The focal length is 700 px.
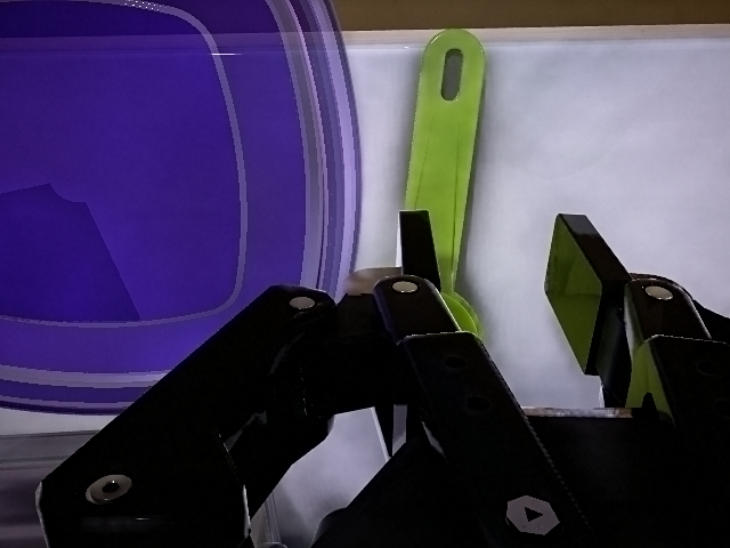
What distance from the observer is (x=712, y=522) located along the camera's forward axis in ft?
0.24

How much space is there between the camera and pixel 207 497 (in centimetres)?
7.9

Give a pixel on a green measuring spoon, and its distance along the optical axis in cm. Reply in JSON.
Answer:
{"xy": [451, 158], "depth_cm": 20.8}

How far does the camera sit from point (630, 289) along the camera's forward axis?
126 millimetres

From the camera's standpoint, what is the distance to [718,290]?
23.5 cm

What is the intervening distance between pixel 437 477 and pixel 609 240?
0.530ft

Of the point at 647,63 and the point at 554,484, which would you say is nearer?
the point at 554,484

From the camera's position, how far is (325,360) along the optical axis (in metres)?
0.12

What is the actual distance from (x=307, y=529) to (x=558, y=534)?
22.8 centimetres

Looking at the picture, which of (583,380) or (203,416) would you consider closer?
(203,416)

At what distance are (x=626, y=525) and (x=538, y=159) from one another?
153mm

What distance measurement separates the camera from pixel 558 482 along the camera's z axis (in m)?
0.08

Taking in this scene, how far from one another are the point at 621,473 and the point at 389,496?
0.096 feet

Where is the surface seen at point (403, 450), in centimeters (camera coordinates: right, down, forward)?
(0.5, 2.4, 9.6)

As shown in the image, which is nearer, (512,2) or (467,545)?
(467,545)

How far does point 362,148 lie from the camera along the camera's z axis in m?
0.21

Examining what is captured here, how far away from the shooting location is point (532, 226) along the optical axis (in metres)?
0.23

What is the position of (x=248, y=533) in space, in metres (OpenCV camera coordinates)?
(-0.014, 0.031, 0.084)
